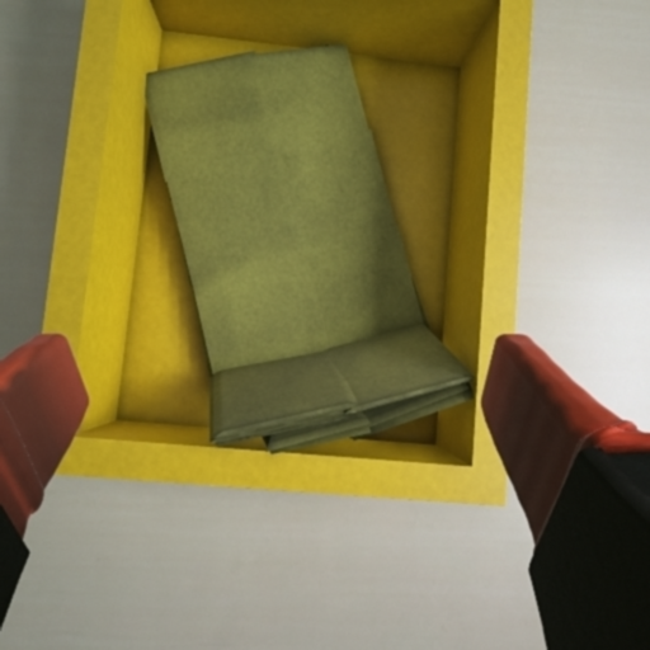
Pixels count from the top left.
point (493,90) side relative to gripper (left/right) ... right
point (465,349) sideways correction ... right by 10.3cm
point (173,615) lateral side relative to the gripper ... left
measured depth of point (493,90) ... 31.6cm
